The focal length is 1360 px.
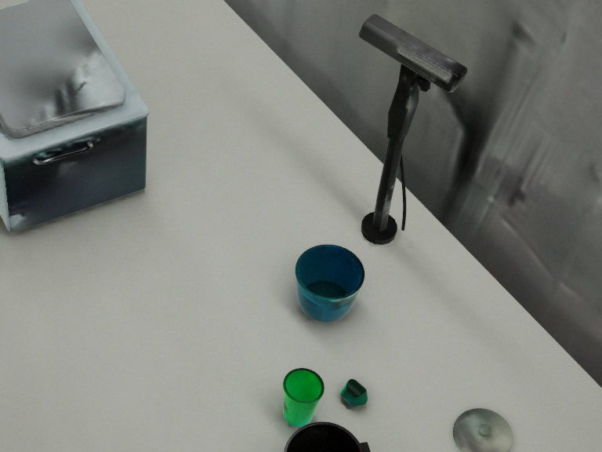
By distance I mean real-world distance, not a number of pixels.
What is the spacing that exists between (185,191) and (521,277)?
1.965 ft

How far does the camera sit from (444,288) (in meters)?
2.209

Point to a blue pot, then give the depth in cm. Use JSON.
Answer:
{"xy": [328, 294], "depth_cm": 217.5}

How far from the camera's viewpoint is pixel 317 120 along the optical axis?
241.8 cm

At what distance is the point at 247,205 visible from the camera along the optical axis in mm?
2279

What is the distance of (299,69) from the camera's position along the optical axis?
8.627ft

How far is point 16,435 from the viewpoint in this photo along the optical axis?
1969mm

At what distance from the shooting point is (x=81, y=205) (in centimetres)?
221.6

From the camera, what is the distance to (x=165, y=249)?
220.6 centimetres

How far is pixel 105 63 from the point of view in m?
2.151

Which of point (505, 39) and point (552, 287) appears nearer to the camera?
point (505, 39)

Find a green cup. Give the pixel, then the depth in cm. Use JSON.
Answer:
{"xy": [303, 395], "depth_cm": 203.3}

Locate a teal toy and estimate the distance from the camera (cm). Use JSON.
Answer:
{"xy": [358, 395], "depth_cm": 202.9}

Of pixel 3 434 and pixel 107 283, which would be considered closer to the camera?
pixel 3 434

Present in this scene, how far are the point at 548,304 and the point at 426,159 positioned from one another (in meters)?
0.344

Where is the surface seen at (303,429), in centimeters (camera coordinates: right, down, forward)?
(0.4, 28.8, 192.1)

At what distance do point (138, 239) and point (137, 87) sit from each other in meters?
0.345

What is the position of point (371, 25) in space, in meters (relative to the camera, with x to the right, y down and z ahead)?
(0.102, -0.288, 1.956)

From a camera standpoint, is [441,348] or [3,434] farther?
[441,348]

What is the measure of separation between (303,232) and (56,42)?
505 mm
